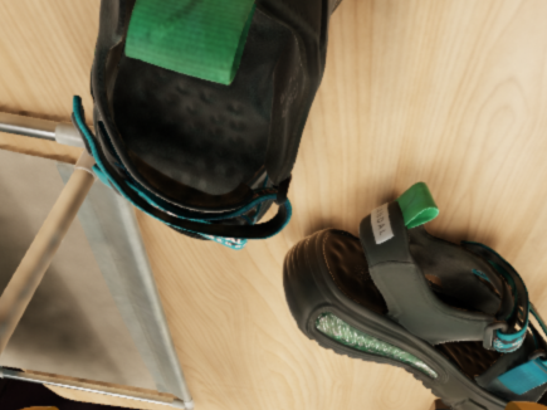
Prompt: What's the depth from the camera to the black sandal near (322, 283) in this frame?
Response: About 23.8 cm.

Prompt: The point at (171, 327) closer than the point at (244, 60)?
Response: No.

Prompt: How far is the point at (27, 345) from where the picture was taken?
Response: About 53.9 cm.

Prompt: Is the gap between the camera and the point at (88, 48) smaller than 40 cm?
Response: Yes.

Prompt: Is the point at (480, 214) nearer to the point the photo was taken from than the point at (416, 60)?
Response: No.

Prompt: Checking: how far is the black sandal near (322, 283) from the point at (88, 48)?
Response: About 15.0 cm.

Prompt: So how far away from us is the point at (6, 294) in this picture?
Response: About 18.8 cm.

